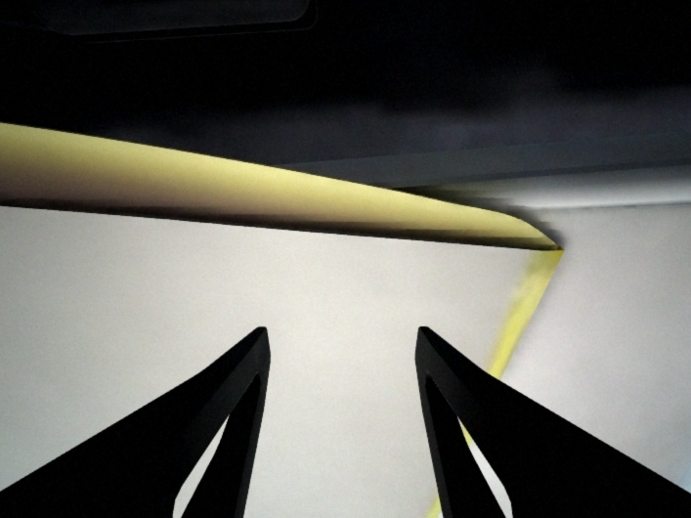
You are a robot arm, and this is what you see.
Input: The spot at pixel (606, 353) is how far from the camera? A rough figure will do. Spell it out.
Output: Twenty-one centimetres
Input: The spot at pixel (614, 474) is how far from the camera? A rough figure will do. Spell it out.
Output: Five centimetres
Input: The spot at pixel (362, 234) is how far from the camera? A rough figure will do. Spell it out.
Output: Seventeen centimetres
Input: The spot at pixel (533, 267) is how far from the camera? A rough figure will do. Spell it out.
Output: Seventeen centimetres
